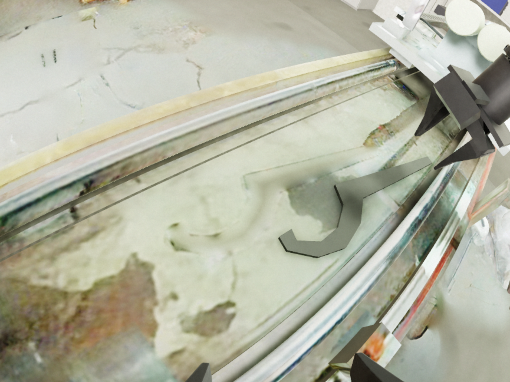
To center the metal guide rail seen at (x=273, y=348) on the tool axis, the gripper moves 0.3 centimeters to the right and 9.9 centimeters down.
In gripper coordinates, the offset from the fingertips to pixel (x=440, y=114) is 21.6 centimeters to the right, 11.5 centimeters up and 23.3 centimeters forward.
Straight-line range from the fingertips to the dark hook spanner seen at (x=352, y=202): 27.6 centimeters.
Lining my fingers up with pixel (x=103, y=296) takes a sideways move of 15.0 centimeters to the left.
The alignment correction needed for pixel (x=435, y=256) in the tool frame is 22.6 centimeters to the right and 7.2 centimeters down.
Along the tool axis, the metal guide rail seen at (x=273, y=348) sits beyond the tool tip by 11.3 centimeters.
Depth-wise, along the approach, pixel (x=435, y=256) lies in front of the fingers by 22.0 centimeters.
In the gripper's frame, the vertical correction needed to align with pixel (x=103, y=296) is 5.1 centimeters down.
